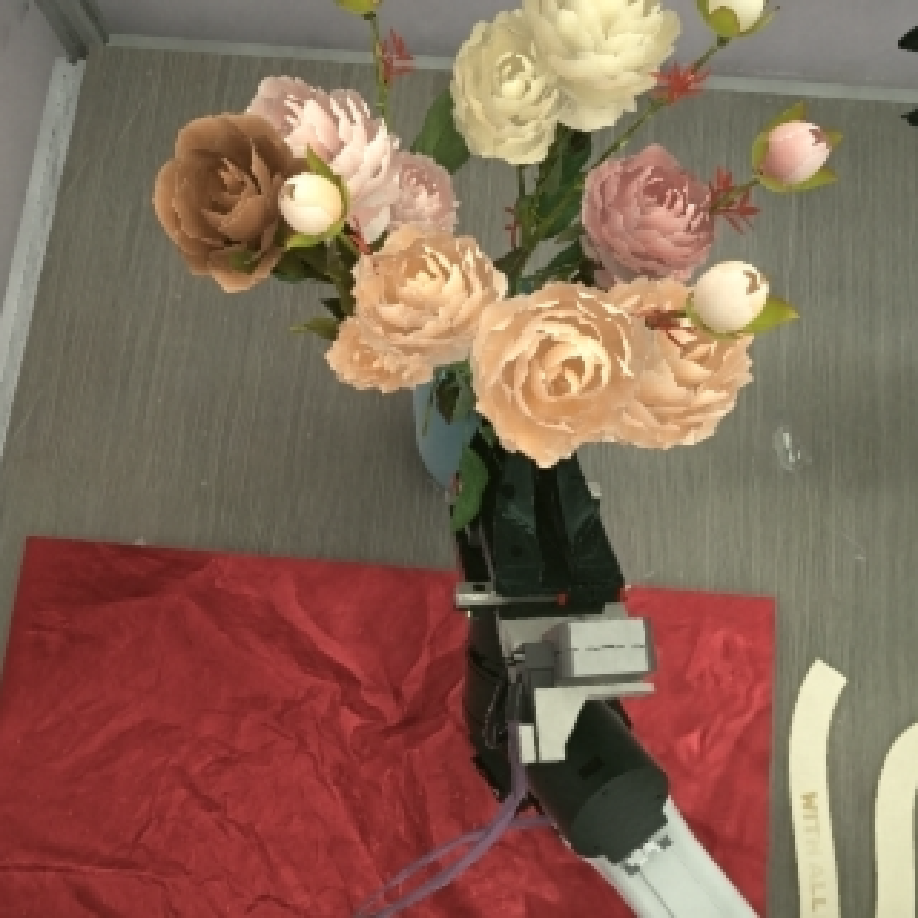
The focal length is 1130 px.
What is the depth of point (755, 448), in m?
0.801
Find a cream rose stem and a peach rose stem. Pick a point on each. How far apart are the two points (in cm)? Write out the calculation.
Cream rose stem: at (509, 96), depth ≈ 46.1 cm
Peach rose stem: at (549, 365), depth ≈ 37.3 cm
Gap in the image plane ≈ 11.8 cm
Depth gap = 46.1 - 37.3 = 8.8 cm
Total distance = √(gap in the image plane² + depth gap²) = √(11.8² + 8.8²) = 14.7 cm
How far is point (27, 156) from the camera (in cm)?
87.9
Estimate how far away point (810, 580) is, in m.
0.777
